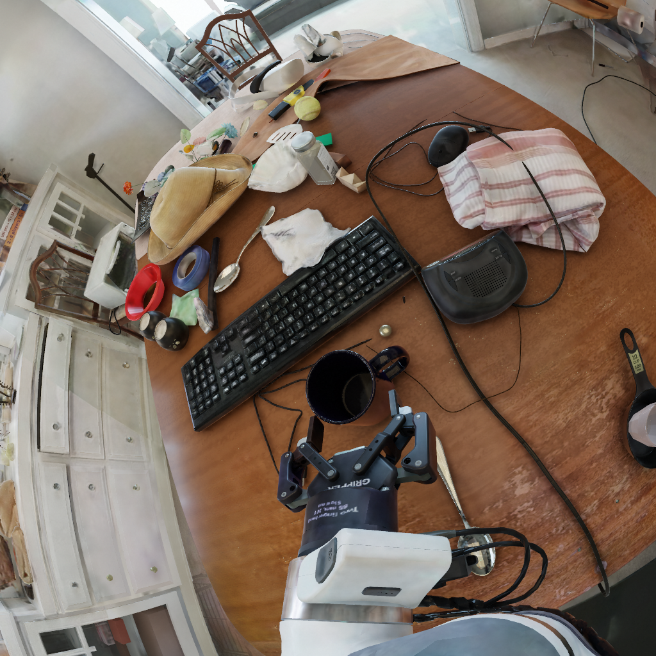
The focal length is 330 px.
- range to the long black cable near x=396, y=239: 44.5 cm
- which nearer the dark blue mug near x=357, y=385 vs the black clock radio near x=475, y=284: the black clock radio
- the striped cloth near x=551, y=158 z-depth: 31.9 cm
- true distance the dark blue mug near x=357, y=385 to the striped cloth near x=551, y=158: 40.9 cm
- the red bowl near x=143, y=288 z distance from camera: 73.5 cm
- 3D distance between the brown sheet near x=362, y=63 and the black clock radio near x=475, y=284: 74.3 cm
